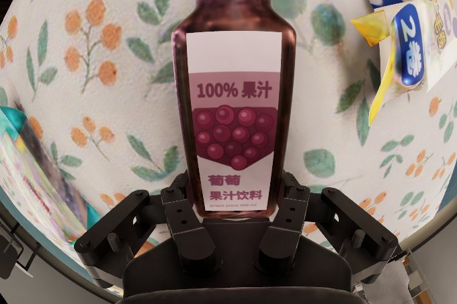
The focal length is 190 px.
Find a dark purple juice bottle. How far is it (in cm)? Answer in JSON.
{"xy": [230, 35], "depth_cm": 7.8}
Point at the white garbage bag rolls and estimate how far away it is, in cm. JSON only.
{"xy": [412, 37], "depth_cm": 7.2}
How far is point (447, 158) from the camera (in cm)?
18.2
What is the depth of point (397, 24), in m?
0.068
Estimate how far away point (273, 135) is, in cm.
10.3
